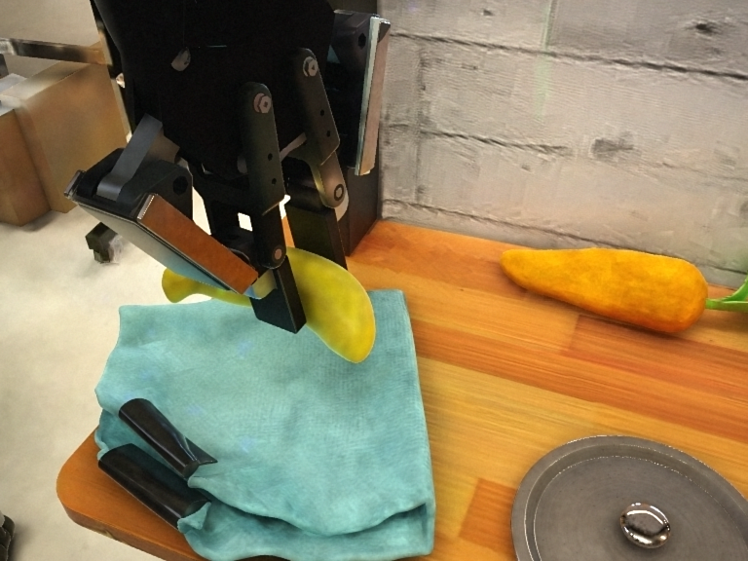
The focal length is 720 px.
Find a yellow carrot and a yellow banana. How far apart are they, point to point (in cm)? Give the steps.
Yellow carrot: at (613, 276), depth ≈ 36.5 cm
Yellow banana: at (330, 311), depth ≈ 27.9 cm
Offset across the image ≈ 13.8 cm
Depth offset = 36.5 - 27.9 = 8.6 cm
Total distance = √(offset across the image² + depth offset²) = √(13.8² + 8.6²) = 16.3 cm
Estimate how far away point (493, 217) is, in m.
0.432
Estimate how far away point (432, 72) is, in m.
0.396
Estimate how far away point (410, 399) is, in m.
0.315
